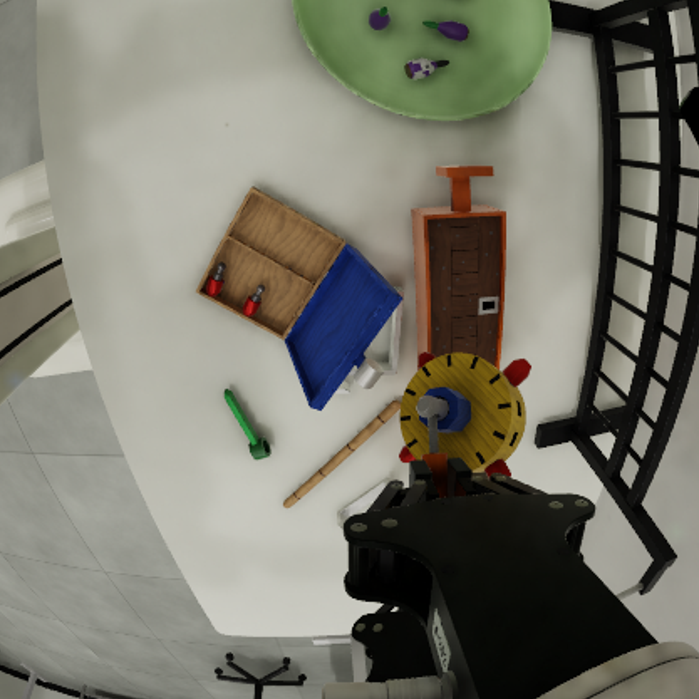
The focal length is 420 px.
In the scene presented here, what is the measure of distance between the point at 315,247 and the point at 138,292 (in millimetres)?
159

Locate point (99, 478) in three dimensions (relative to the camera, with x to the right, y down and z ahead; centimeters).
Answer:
(-96.7, 50.2, 135.6)

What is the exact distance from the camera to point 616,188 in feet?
0.938

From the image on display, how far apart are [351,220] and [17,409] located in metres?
1.563

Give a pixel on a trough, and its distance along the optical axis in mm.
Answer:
(456, 294), 309 mm

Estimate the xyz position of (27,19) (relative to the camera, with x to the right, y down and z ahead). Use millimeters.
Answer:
(-903, -953, 652)

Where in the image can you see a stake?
[260, 453]

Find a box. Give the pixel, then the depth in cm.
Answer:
(304, 258), 32.2 cm

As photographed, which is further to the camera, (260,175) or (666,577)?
(666,577)

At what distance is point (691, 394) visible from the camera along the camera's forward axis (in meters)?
0.330

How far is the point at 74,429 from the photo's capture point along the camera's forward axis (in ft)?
4.104

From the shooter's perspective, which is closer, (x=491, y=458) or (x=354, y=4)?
(x=491, y=458)

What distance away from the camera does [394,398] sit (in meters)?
0.390

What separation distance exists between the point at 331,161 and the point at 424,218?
0.085 m

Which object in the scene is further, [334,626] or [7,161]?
[7,161]

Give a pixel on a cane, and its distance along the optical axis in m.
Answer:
[314,478], 0.417 m

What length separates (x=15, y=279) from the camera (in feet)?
1.565

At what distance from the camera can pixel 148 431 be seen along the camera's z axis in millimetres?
389

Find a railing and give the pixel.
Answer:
(632, 36)

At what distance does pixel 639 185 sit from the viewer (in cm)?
31.0

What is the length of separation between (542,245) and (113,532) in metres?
1.904

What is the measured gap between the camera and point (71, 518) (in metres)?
1.460
